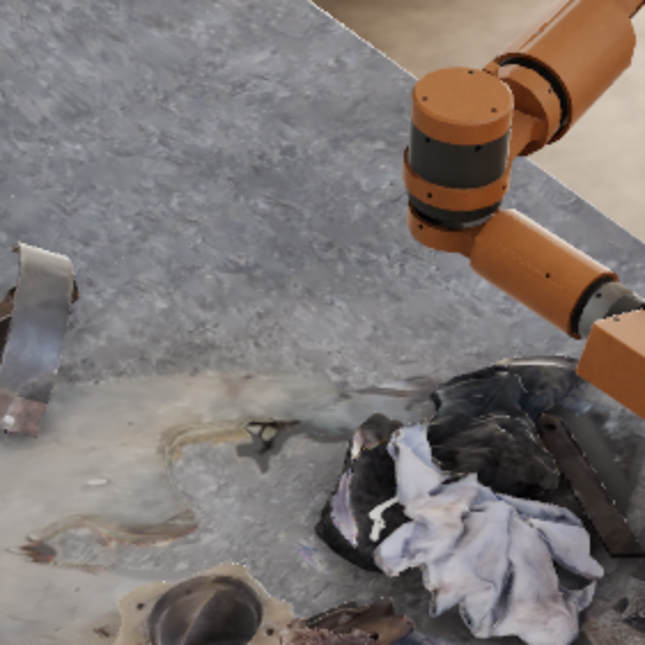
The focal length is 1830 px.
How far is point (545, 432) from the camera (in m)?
1.339
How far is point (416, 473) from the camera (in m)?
1.247
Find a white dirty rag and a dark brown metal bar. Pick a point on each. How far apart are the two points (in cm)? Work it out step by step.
White dirty rag: at (499, 563), depth ≈ 119.8 cm
Dark brown metal bar: at (579, 478), depth ≈ 130.3 cm
Gap in the image plane ≈ 7.7 cm
Depth gap = 130.3 − 119.8 = 10.5 cm
Total distance = √(gap in the image plane² + depth gap²) = √(7.7² + 10.5²) = 13.0 cm
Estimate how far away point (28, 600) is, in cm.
125.9
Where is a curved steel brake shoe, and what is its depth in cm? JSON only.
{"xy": [28, 329], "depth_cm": 137.1}
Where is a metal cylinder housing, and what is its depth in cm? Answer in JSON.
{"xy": [175, 627], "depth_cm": 119.5}
